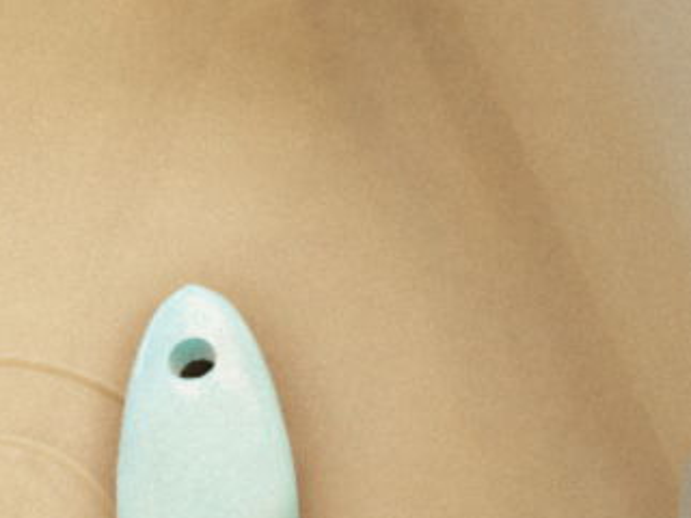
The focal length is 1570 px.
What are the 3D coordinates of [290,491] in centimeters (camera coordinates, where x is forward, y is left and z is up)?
(17.4, 0.6, -2.6)

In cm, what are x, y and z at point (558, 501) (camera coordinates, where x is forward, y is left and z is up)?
(17.7, -2.4, -2.7)

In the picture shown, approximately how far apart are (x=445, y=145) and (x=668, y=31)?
2.58 inches

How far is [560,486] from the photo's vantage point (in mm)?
177

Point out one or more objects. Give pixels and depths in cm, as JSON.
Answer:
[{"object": "spatula", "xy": [219, 482], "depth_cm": 17.2}]

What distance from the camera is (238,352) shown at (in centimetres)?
18.0

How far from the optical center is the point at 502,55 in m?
0.182

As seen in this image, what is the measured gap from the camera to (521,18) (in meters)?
0.171

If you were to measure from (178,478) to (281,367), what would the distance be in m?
0.022

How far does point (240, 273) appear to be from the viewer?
19.4cm

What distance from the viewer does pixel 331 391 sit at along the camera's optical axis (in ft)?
0.610

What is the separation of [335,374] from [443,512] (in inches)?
0.84

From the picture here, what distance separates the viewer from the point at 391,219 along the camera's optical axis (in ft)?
0.643

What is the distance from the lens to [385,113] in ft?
0.664
